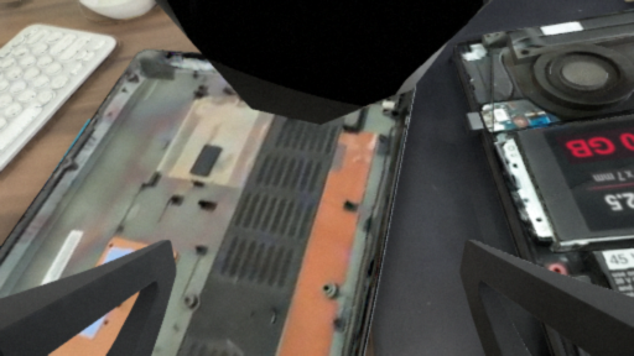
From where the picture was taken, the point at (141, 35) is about 0.407 metres away.
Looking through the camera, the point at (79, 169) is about 0.286 metres away.
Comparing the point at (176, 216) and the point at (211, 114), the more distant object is the point at (211, 114).
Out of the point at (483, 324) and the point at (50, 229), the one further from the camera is the point at (50, 229).
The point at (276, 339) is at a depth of 0.201 metres.
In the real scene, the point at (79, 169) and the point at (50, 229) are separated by 0.047 metres, point to point.
